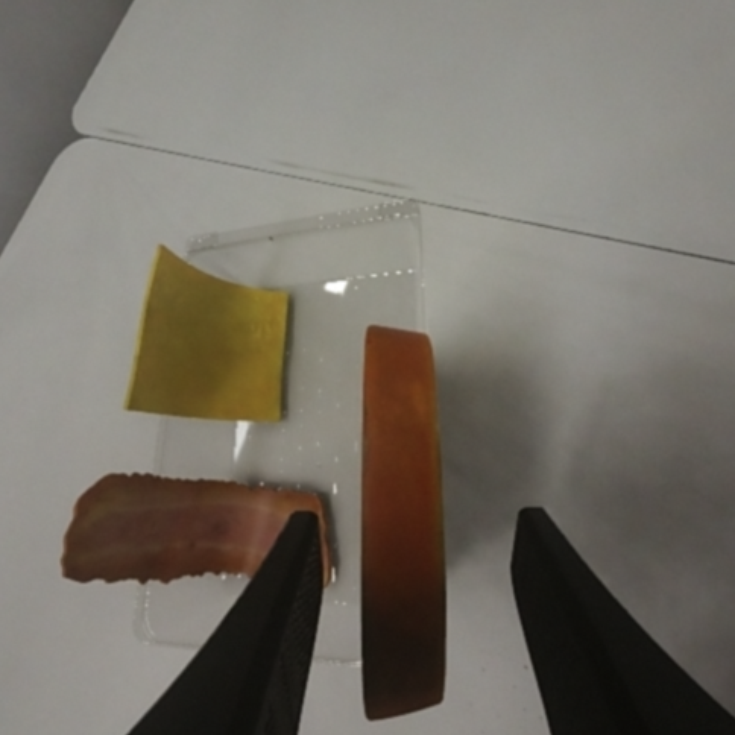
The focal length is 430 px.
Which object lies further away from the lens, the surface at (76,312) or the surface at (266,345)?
Seen from the camera, of the surface at (76,312) and the surface at (266,345) the further one is the surface at (76,312).
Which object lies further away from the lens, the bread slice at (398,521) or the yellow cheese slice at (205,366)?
Seen from the camera, of the bread slice at (398,521) and the yellow cheese slice at (205,366) the further one is the yellow cheese slice.
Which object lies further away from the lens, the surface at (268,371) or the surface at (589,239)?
Seen from the camera, of the surface at (268,371) and the surface at (589,239) the further one is the surface at (268,371).
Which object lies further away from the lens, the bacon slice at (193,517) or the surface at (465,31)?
Seen from the camera, of the bacon slice at (193,517) and the surface at (465,31) the further one is the surface at (465,31).
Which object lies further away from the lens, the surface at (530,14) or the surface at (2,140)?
Seen from the camera, of the surface at (530,14) and the surface at (2,140) the further one is the surface at (2,140).
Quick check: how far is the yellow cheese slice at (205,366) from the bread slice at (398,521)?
The distance separating the yellow cheese slice at (205,366) and the bread slice at (398,521) is roughly 0.178 m.
